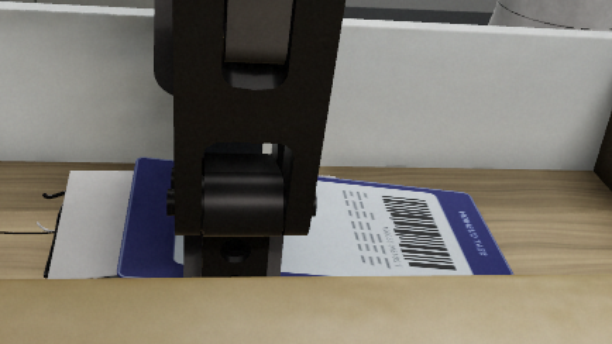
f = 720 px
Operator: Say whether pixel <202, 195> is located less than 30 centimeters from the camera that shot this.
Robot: Yes
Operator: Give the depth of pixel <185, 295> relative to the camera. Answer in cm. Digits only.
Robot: 9.6
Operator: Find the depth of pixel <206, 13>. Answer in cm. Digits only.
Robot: 10.1
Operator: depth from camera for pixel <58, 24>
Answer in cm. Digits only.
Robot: 25.2
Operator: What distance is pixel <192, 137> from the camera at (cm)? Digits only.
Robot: 11.5
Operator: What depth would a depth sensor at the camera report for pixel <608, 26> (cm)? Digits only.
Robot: 56.6
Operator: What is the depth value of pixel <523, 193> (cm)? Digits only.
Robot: 28.3
